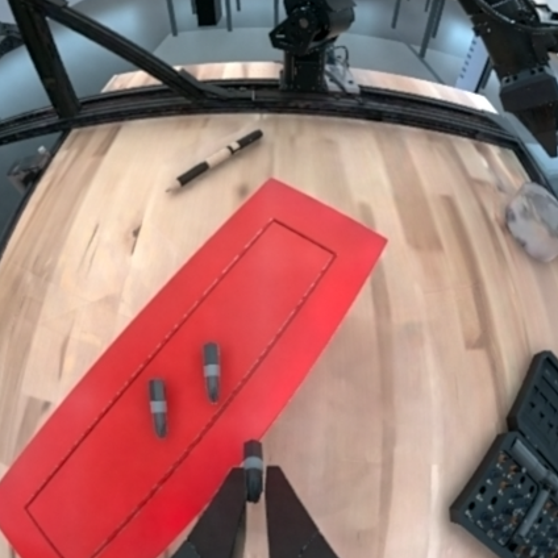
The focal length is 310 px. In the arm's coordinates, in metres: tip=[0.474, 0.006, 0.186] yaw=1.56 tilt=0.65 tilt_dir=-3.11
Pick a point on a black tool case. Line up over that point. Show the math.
Black tool case: at (540, 420)
Going straight down, the gripper lands at: (258, 454)
Error right in the picture: about 0.257 m
Error up in the picture: about -0.016 m (measured in the arm's xy plane; from this camera angle, the point appears above the landing spot)
Picture right, in the arm's axes = (cos(yaw), sin(yaw)) = (cos(1.56), sin(1.56)) = (0.011, 1.000)
Picture up, in the arm's axes = (-sin(yaw), cos(yaw)) = (-1.000, 0.011)
Move = error right * picture right + error up * picture up = 0.257 * (0.011, 1.000) + (-0.016) * (-1.000, 0.011) = (0.019, 0.257) m
New position = tip + move = (0.474, 0.006) + (0.019, 0.257) = (0.493, 0.263) m
Distance to move = sqrt(0.019^2 + 0.257^2) = 0.258 m
Lined up before the move (within 0.02 m)? 0.258 >= 0.02, so no
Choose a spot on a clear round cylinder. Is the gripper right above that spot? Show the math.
Clear round cylinder: at (527, 211)
Going straight down, the gripper lands at: (258, 454)
Error right in the picture: about 0.308 m
Error up in the picture: about 0.199 m
Picture right, in the arm's axes = (cos(yaw), sin(yaw)) = (cos(1.56), sin(1.56)) = (0.011, 1.000)
Picture up, in the arm's axes = (-sin(yaw), cos(yaw)) = (-1.000, 0.011)
Move = error right * picture right + error up * picture up = 0.308 * (0.011, 1.000) + 0.199 * (-1.000, 0.011) = (-0.196, 0.310) m
New position = tip + move = (0.474, 0.006) + (-0.196, 0.310) = (0.278, 0.316) m
Distance to move = sqrt((-0.196)^2 + 0.310^2) = 0.367 m
Lined up (within 0.02 m)? 0.367 >= 0.02, so no
